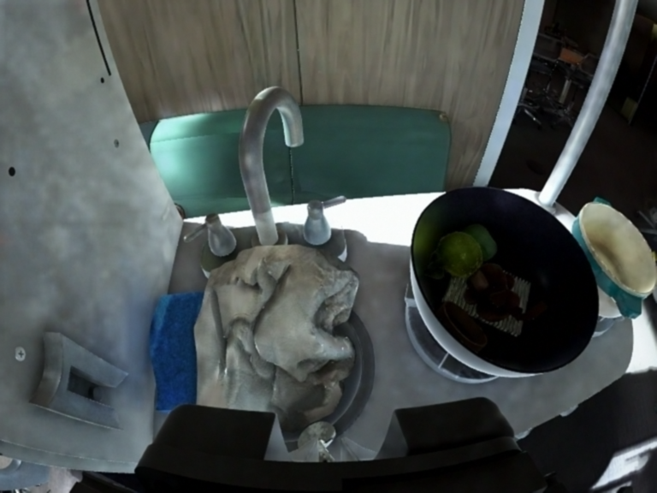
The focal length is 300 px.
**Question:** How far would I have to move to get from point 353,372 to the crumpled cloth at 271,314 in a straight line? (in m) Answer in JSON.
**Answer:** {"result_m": 0.101}

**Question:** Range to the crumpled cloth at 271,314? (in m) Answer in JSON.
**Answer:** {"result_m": 0.228}

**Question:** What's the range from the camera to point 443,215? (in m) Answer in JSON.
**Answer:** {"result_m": 0.253}

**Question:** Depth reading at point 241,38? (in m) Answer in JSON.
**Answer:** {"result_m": 1.081}

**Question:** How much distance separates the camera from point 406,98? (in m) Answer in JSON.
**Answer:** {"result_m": 1.292}

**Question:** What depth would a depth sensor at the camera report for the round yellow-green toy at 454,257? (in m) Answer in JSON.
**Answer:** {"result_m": 0.233}

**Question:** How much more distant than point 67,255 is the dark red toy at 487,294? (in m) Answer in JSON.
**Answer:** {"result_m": 0.067}

